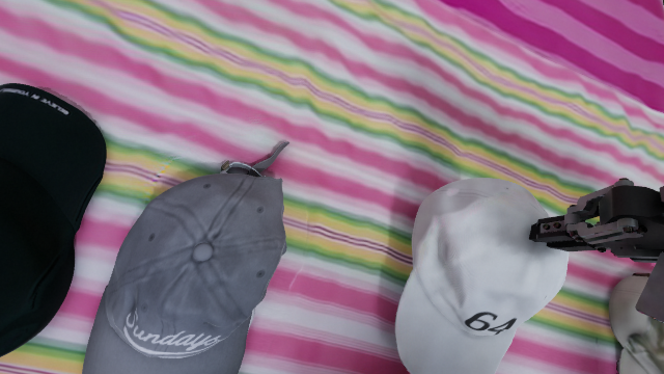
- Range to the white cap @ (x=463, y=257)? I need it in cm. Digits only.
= 31.2
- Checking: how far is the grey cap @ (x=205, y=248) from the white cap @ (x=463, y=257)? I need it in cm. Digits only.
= 26.2
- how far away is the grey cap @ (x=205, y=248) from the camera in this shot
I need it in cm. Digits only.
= 24.0
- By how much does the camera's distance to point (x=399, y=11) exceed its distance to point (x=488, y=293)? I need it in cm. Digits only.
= 24.7
